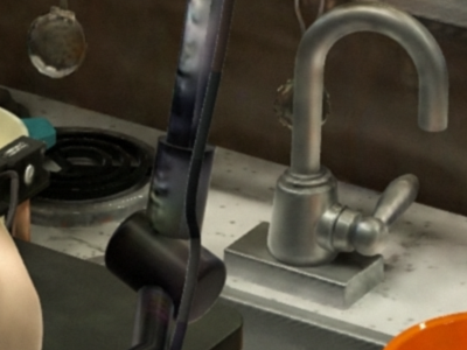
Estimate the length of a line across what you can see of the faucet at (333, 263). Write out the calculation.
Real size ≈ 7.9 cm
Edge pixels: (270, 216), (370, 291)
Size in pixels = √((370 − 270)² + (291 − 216)²) = 125 px
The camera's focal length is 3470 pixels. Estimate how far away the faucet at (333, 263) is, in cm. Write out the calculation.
Depth = focal length × real size ÷ size in pixels = 3470 × 7.9 ÷ 125 = 219.3 cm
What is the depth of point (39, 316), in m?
1.522
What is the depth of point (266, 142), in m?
2.380
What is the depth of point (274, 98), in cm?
236.3
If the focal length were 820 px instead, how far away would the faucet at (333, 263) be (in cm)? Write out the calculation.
Depth = focal length × real size ÷ size in pixels = 820 × 7.9 ÷ 125 = 51.8 cm
